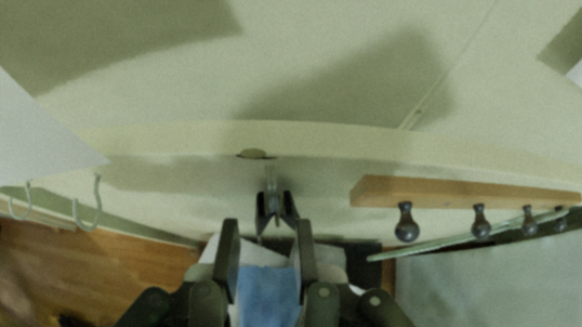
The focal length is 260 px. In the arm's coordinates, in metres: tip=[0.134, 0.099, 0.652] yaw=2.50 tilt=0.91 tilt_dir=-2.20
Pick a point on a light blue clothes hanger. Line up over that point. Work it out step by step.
Light blue clothes hanger: at (407, 251)
Where the gripper would land: (278, 255)
Error right in the picture ≈ 0.187 m
Error up in the picture ≈ -0.009 m
Picture right, in the arm's axes = (cos(yaw), sin(yaw)) = (cos(2.50), sin(2.50)) = (-0.801, 0.598)
Picture up, in the arm's axes = (-sin(yaw), cos(yaw)) = (-0.598, -0.801)
Move = error right × picture right + error up × picture up = 0.187 × (-0.801, 0.598) + (-0.009) × (-0.598, -0.801) = (-0.144, 0.119) m
New position = tip + move = (0.134, 0.099) + (-0.144, 0.119) = (-0.010, 0.218) m
Length of the move = √((-0.144)² + 0.119²) = 0.187 m
Already lined up (within 0.02 m)? 0.187 ≥ 0.02, so no
